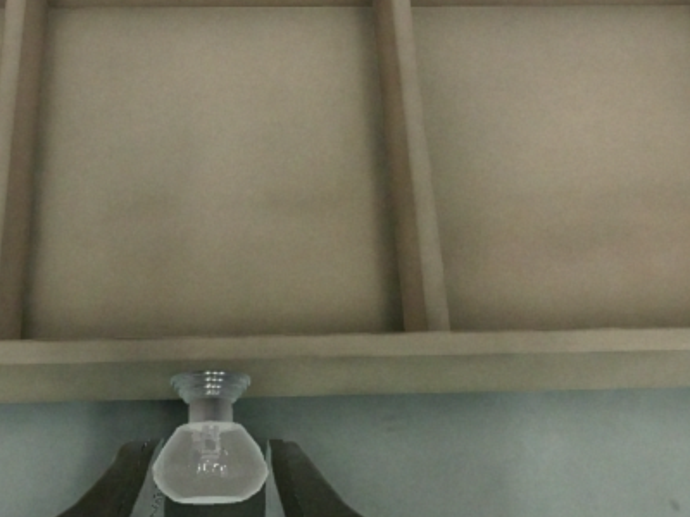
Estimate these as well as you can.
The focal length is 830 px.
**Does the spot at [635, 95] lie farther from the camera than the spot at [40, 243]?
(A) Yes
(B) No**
(A)

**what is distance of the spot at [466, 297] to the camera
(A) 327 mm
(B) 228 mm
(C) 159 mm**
(C)

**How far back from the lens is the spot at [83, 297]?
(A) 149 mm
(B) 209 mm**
(A)

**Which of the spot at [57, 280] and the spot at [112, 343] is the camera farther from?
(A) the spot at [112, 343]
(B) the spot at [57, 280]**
(B)

